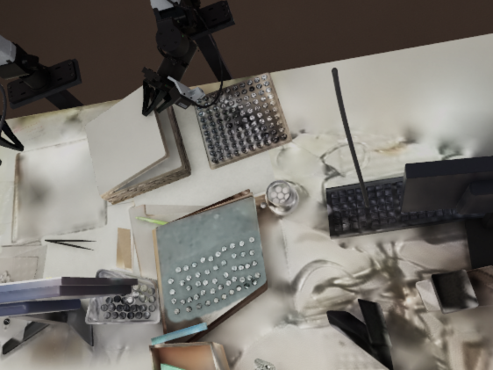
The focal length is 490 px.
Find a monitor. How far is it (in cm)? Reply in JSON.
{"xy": [47, 295], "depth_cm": 82.2}
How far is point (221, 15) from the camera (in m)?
1.339
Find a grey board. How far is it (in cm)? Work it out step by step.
Position in the image: (210, 236)
Opposite edges: (200, 209), (217, 325)
Size in the image = √((217 − 200)² + (325 − 209)²) = 117 px
Real size ≈ 27.3 cm
Depth = focal length × real size ÷ size in the image = 490 × 27.3 ÷ 117 = 114.3 cm
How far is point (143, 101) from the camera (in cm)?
115.8
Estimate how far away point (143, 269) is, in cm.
116.3
